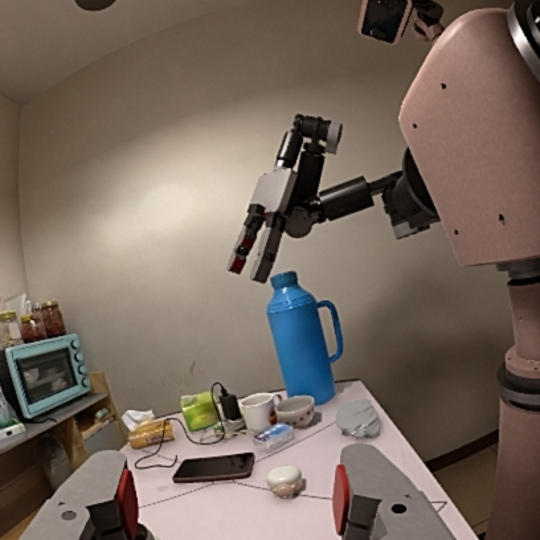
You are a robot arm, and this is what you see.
Q: How far does the camera sit from the large blue vacuum flask located at (x=303, y=379)?
A: approximately 78 cm
Q: Give the depth of the black smartphone located at (x=215, y=473) relative to the camera.
A: approximately 51 cm
Q: Is pixel (x=413, y=539) farther from the camera than the white printed bowl located at (x=299, y=412)? Yes or no?
A: no
Q: Determine whether pixel (x=144, y=302) is located at a distance greater than 97 cm from the camera. Yes or no?
A: yes
Q: Pixel (x=65, y=199) — depth?
A: approximately 133 cm
Q: Quick check: how far is the black smartphone located at (x=215, y=473) from the white printed bowl located at (x=299, y=412)?
A: approximately 24 cm
